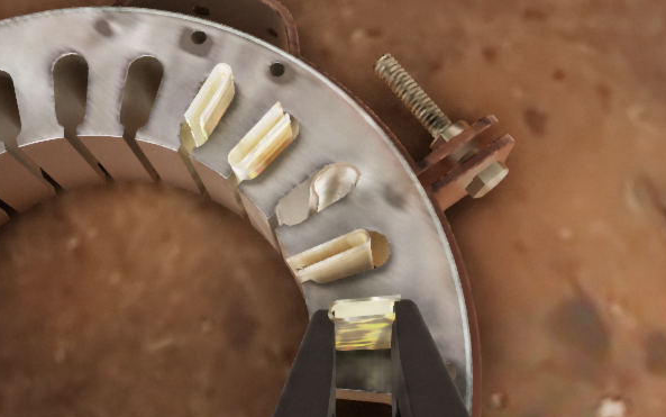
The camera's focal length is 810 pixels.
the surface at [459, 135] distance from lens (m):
0.16
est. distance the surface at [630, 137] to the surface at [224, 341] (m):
0.10
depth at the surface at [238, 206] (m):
0.17
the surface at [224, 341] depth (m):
0.17
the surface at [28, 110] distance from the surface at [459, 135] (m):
0.08
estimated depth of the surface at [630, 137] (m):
0.18
